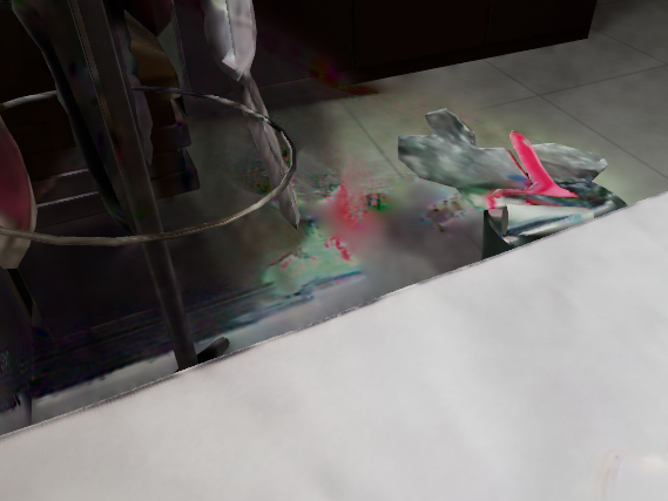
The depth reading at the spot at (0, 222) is 49.5 cm.
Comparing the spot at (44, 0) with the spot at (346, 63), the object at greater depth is the spot at (346, 63).
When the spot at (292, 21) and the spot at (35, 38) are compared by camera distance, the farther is the spot at (292, 21).
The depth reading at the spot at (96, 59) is 48.6 cm.
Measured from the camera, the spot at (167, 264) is 64.5 cm away.
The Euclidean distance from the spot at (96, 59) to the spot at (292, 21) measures 122.1 cm.
